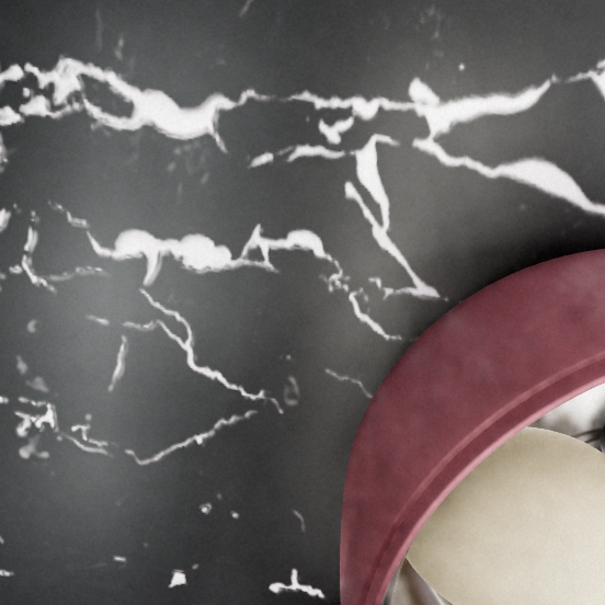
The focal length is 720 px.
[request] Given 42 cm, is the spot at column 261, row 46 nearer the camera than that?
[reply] Yep.
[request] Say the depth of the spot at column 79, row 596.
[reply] I'd say 21.1 cm.
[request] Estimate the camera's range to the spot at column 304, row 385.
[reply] It's roughly 19.0 cm from the lens.
